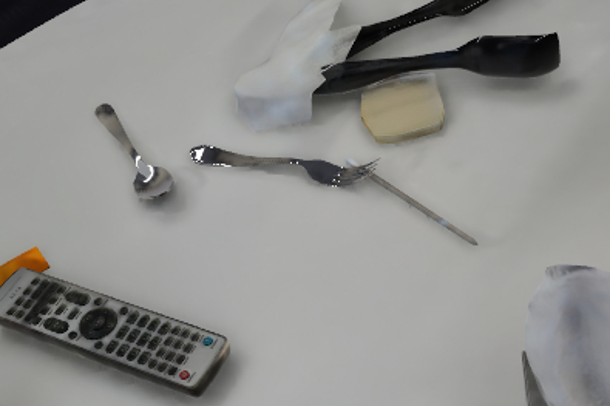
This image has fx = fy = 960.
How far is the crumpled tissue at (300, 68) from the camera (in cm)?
85.7
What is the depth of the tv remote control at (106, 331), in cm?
75.9
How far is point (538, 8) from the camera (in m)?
0.903
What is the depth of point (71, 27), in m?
1.002
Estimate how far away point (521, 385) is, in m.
0.658
